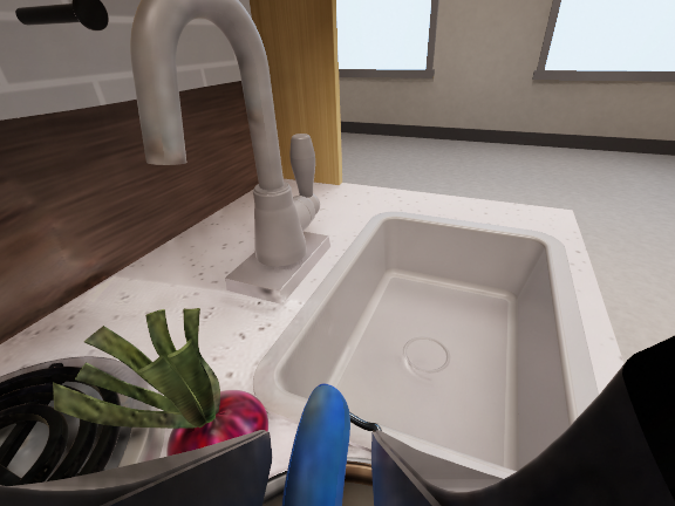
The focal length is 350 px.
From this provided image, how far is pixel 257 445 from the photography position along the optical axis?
0.088 meters

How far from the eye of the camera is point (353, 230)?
0.360 m

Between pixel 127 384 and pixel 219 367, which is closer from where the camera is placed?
pixel 127 384

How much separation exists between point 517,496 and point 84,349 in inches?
11.08

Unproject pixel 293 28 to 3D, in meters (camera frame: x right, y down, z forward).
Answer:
(-0.049, -0.252, 0.391)

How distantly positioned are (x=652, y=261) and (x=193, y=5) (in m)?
1.741

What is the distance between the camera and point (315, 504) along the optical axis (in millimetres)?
99

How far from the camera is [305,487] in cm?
10.2

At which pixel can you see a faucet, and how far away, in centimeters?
(166,130), 17.0 centimeters

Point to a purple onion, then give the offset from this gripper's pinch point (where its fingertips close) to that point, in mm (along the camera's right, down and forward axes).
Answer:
(183,374), offset (-47, -16, 14)

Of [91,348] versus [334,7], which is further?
[334,7]

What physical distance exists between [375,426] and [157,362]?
0.262 ft

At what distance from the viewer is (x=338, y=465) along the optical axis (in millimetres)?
107

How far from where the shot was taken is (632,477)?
0.013 meters

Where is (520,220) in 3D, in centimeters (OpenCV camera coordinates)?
(19.6, -3.5, 36.3)

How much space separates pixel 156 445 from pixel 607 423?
0.669ft

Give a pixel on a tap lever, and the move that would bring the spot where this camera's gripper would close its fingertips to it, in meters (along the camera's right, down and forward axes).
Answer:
[299, 142], offset (-0.026, -0.149, 0.186)

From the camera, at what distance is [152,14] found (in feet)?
0.508

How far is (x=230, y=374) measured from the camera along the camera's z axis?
0.694 feet

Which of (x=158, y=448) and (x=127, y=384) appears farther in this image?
(x=158, y=448)

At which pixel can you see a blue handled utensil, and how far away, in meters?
(318, 432), 0.113 meters
